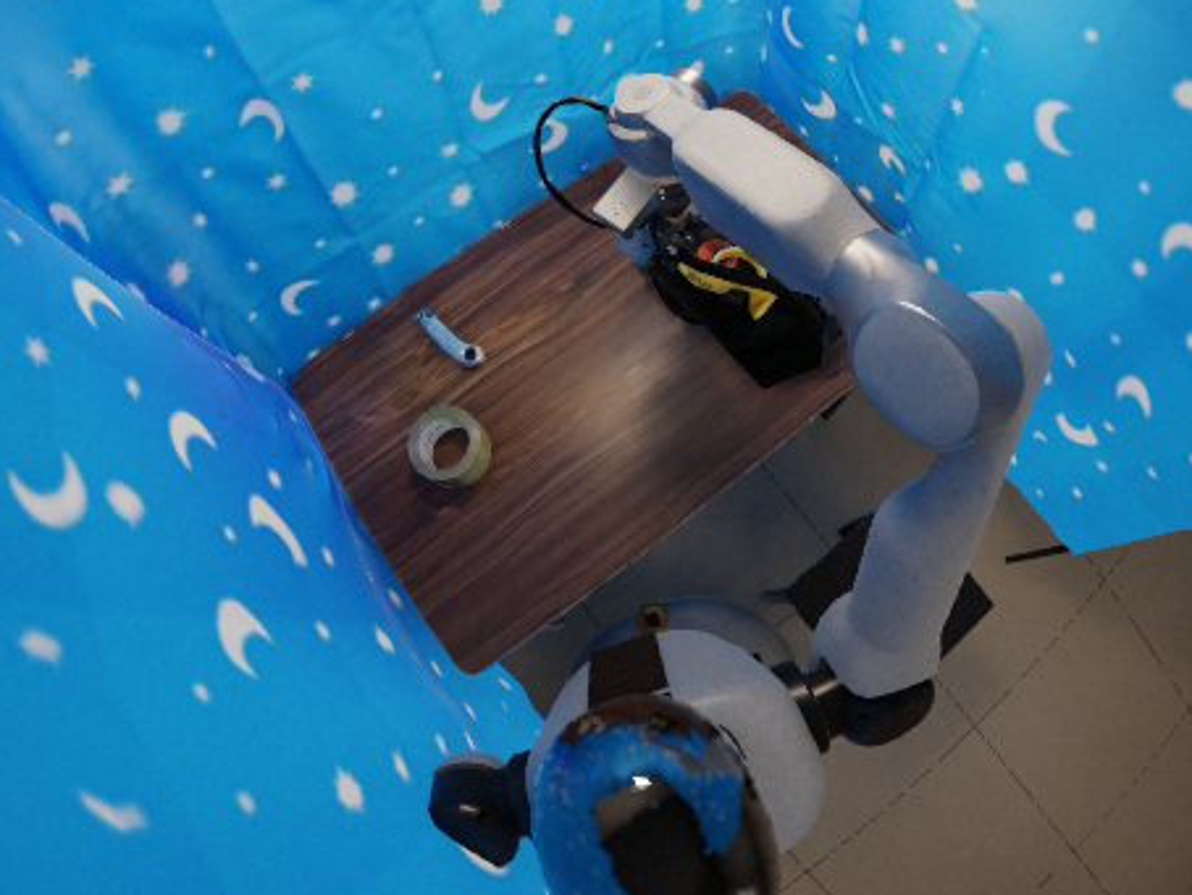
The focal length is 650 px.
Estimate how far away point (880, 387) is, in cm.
39.8
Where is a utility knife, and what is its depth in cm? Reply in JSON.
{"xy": [445, 339], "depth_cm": 102.4}
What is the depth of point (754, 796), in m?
0.300
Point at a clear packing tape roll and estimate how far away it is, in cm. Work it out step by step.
Pixel: (421, 452)
Edges: (417, 417), (477, 477)
Span in the image = sqrt((477 - 417)**2 + (477 - 417)**2) = 85 px
Actual span ~ 12.9 cm
Distance = focal length * actual span / span in the image = 650 * 12.9 / 85 = 98.6 cm
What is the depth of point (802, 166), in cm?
44.6
